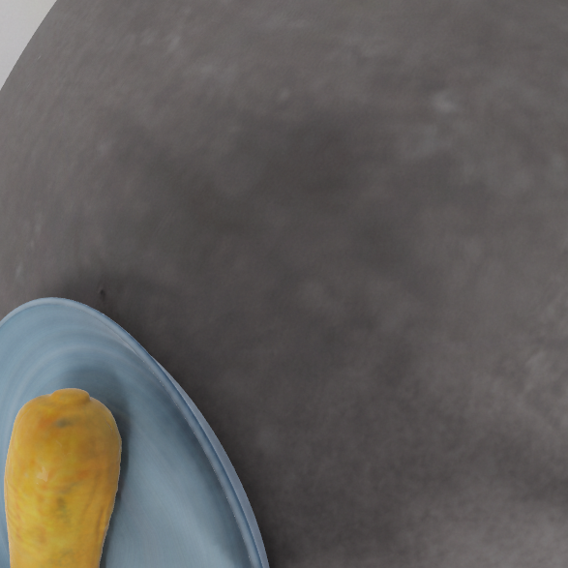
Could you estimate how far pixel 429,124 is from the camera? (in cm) 12cm
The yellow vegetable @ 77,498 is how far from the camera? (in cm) 11cm
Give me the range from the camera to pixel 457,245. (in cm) 11cm
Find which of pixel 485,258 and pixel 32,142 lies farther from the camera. Pixel 32,142
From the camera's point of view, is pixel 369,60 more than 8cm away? Yes
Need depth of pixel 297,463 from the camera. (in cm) 12cm
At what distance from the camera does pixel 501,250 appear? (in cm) 11cm
